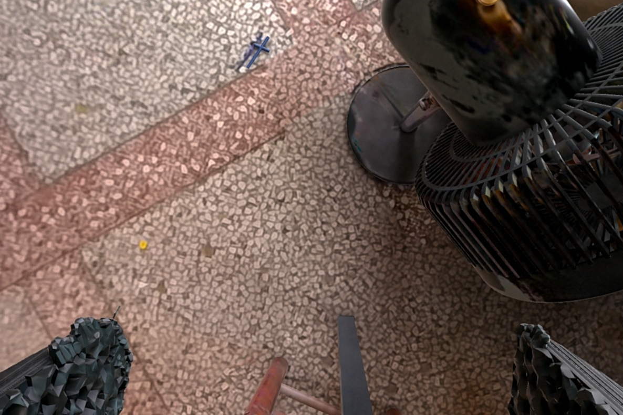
Compared with the jaws, is the point at (608,245) on the left or the right?
Right
Align with the point at (618,230): left or right?
Right
Please report the distance between the lens and the point at (618,230). Roughly is fine.
15 inches
Lateral shift needed to align the end effector with the point at (564,142)? Roughly is fine.
6 inches right
